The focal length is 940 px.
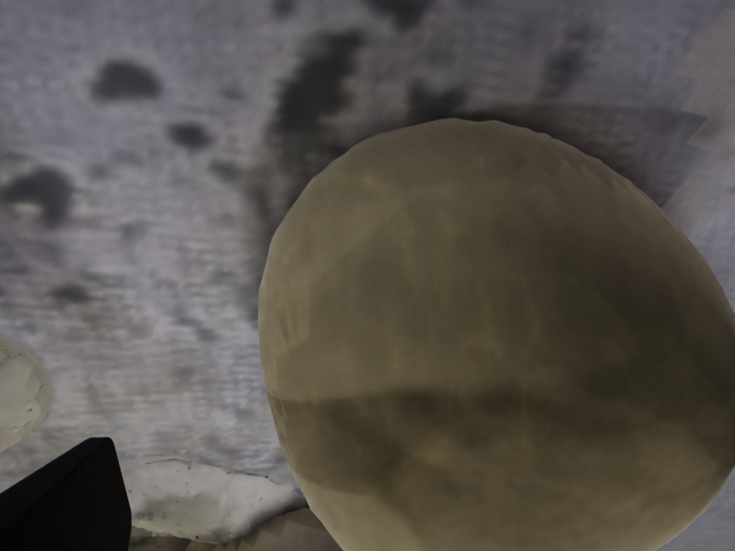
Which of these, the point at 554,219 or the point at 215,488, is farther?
the point at 215,488

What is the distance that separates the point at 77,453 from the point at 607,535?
6.1cm

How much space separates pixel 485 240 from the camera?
9.2 cm

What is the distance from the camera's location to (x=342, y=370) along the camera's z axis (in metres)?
0.095

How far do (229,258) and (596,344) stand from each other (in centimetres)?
5.3

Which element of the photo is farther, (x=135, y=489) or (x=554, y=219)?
(x=135, y=489)

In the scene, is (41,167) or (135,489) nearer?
(41,167)

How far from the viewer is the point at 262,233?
4.83 inches

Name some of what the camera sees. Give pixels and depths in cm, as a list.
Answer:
- pale dough ball (519, 420): 9.1 cm

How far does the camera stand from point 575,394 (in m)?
0.092

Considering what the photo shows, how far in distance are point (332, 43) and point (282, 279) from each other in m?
0.026

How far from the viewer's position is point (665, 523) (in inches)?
4.33

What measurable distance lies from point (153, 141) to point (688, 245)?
6.3 cm

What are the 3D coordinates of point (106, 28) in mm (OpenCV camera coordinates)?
(-26, -25, 94)

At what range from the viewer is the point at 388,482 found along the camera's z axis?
0.098 m

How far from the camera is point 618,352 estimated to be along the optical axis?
94 mm

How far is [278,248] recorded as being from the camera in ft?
0.350

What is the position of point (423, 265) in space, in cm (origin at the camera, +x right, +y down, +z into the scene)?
(0.5, -0.1, 9.2)
